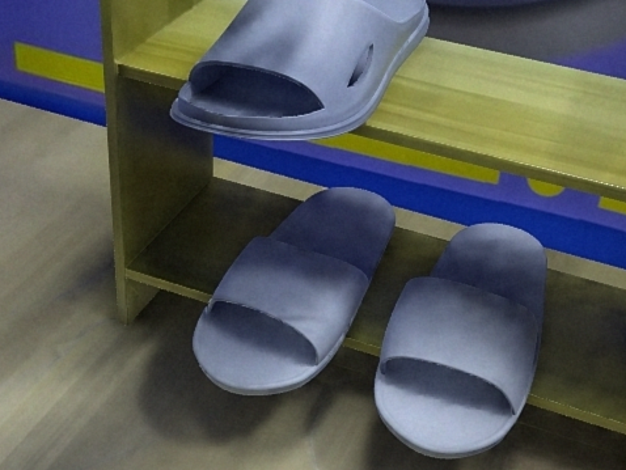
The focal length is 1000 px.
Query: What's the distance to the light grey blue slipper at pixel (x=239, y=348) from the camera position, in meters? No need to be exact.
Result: Around 0.71 m.
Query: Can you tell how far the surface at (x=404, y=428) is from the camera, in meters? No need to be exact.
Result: Close to 0.65 m.
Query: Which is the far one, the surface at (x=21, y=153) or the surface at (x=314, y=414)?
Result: That's the surface at (x=21, y=153).
